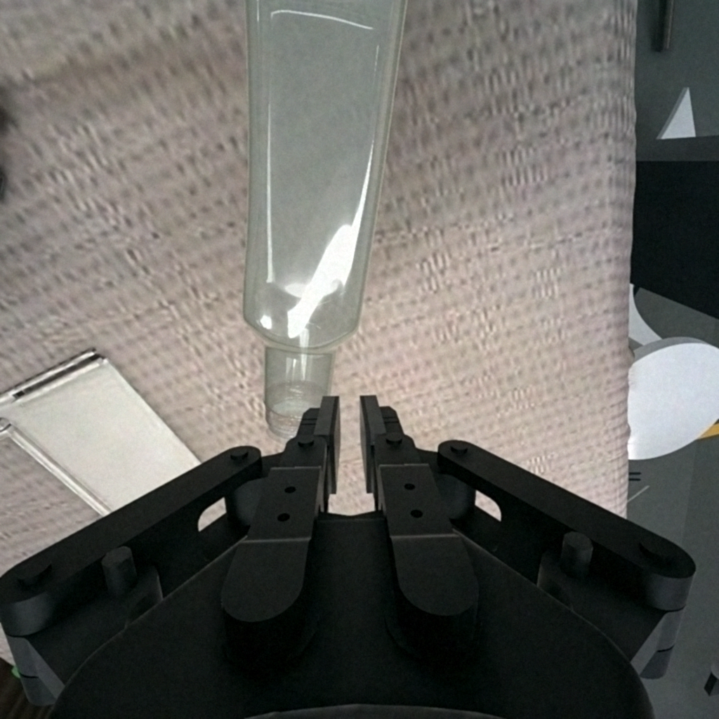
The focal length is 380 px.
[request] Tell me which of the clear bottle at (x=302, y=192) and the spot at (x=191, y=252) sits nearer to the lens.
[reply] clear bottle at (x=302, y=192)
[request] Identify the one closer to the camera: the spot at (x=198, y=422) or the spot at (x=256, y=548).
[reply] spot at (x=256, y=548)
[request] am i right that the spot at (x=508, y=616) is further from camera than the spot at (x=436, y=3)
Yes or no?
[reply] no
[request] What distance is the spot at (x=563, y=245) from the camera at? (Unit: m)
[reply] 0.228
